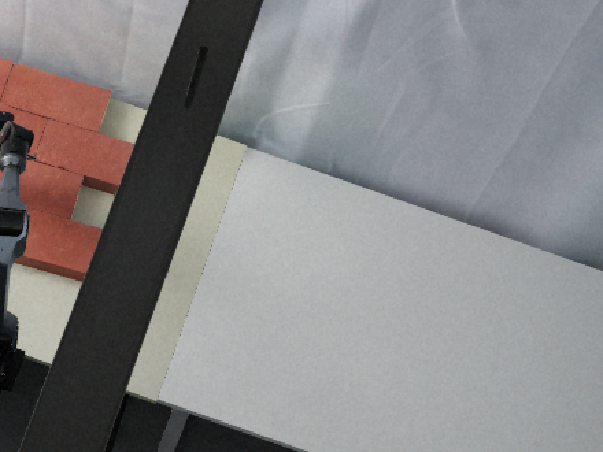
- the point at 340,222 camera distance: 15.0 ft.
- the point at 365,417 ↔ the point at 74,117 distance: 3.2 ft.
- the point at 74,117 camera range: 14.7 ft.
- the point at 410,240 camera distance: 15.0 ft.
